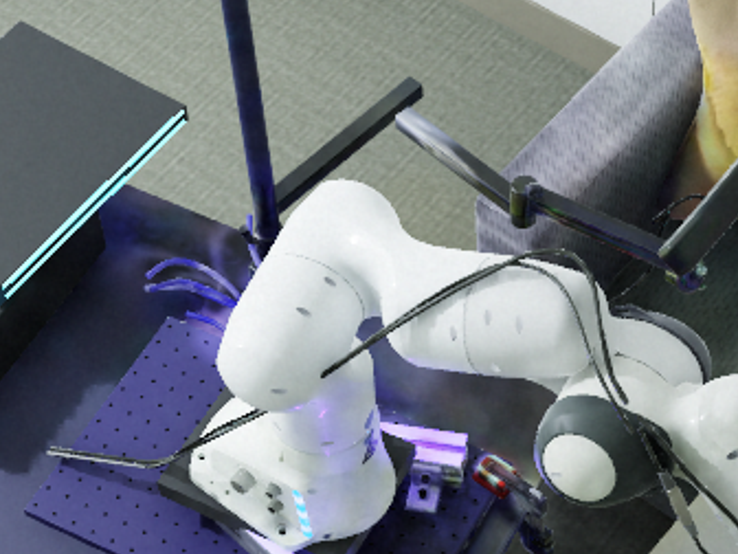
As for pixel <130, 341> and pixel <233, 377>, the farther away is pixel <130, 341>.
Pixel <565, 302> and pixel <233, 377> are 0.32 m apart.
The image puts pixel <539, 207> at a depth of 2.39 m.
